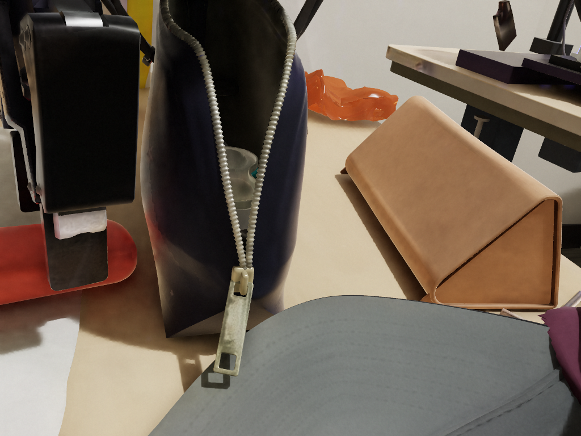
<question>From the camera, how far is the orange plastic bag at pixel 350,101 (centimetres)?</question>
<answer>Its depth is about 52.3 cm.</answer>
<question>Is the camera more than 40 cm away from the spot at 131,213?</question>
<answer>nope</answer>
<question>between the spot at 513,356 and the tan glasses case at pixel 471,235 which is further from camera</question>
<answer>The tan glasses case at pixel 471,235, I'd say.</answer>
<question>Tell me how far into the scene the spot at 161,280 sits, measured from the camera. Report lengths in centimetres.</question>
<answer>It's 23.4 cm away.</answer>
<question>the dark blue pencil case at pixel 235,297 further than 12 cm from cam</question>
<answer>yep</answer>
